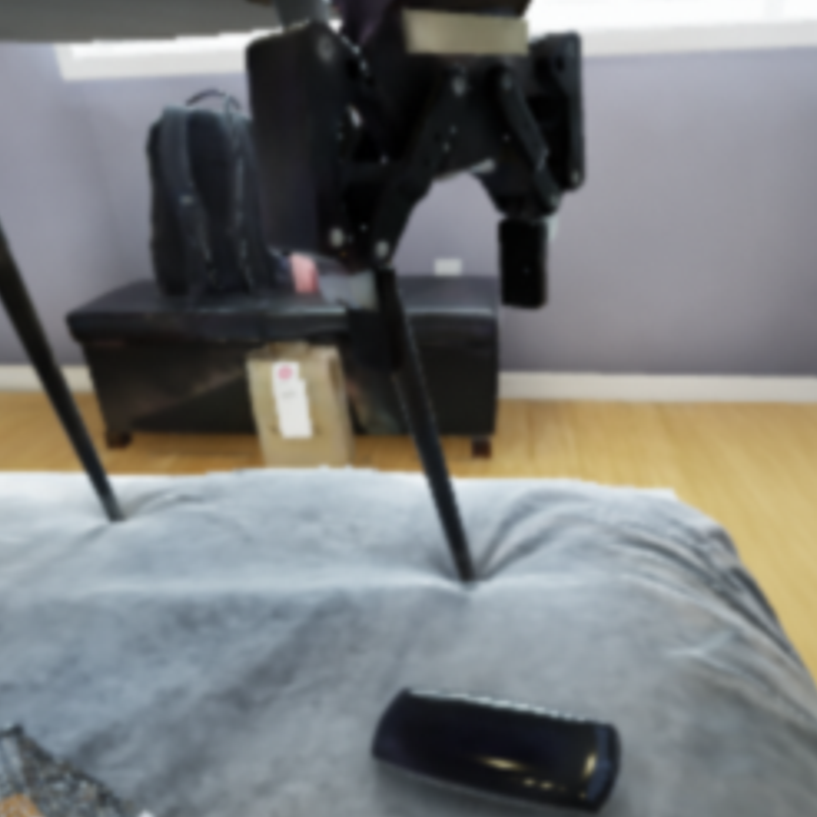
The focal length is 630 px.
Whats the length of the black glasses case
I'd say 0.16 m.

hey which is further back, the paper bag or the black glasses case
The farther one is the paper bag.

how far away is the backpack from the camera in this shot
That's 1.73 m.

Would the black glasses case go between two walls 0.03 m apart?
No

